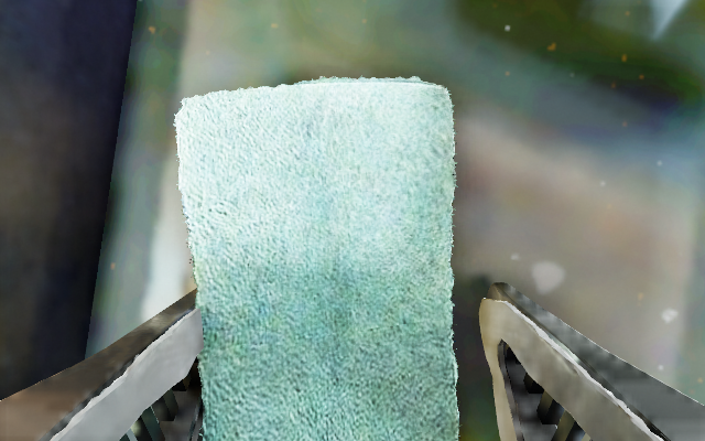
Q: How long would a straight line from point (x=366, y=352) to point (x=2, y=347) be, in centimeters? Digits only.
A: 7.8
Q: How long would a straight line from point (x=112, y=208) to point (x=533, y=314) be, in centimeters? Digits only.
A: 10.5
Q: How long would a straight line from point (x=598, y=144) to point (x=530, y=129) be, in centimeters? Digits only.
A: 1.7
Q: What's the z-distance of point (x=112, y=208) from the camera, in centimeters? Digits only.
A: 10.9
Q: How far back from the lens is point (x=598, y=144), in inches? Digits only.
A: 4.0
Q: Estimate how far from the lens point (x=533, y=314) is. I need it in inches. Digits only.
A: 3.0
